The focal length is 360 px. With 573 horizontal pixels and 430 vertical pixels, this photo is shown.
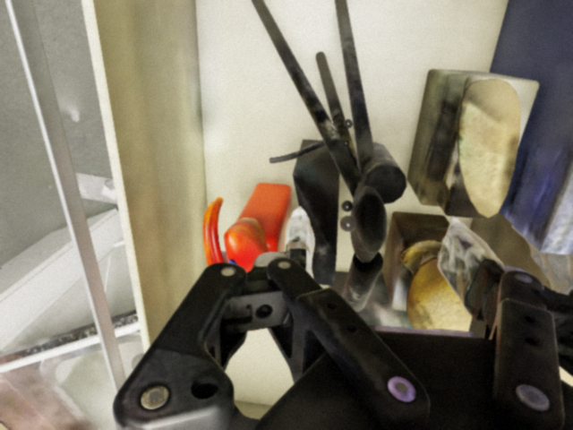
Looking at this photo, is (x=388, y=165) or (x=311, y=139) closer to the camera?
(x=388, y=165)

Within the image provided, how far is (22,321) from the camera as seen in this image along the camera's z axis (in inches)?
41.09

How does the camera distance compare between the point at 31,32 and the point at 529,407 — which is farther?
the point at 31,32

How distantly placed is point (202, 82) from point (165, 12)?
3.75 inches

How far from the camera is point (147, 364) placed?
0.079 metres

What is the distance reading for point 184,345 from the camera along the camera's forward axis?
8.5cm

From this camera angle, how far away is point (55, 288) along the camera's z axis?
1173mm

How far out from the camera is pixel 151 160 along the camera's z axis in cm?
28.6

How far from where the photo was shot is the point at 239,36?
0.355 meters

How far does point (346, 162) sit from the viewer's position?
203 millimetres

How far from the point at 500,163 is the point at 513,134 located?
2.2 centimetres

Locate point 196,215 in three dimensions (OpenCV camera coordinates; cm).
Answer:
(-10.2, 0.1, 40.4)

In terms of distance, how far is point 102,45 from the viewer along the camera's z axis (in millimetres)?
212

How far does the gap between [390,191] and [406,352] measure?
0.108 m

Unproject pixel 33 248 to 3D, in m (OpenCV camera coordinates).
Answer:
(-1.034, 0.137, 1.455)

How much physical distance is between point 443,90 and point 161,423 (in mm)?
308

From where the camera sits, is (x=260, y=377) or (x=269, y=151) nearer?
(x=269, y=151)

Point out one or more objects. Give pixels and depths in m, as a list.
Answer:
- small black tripod [365, 186]: 0.182 m
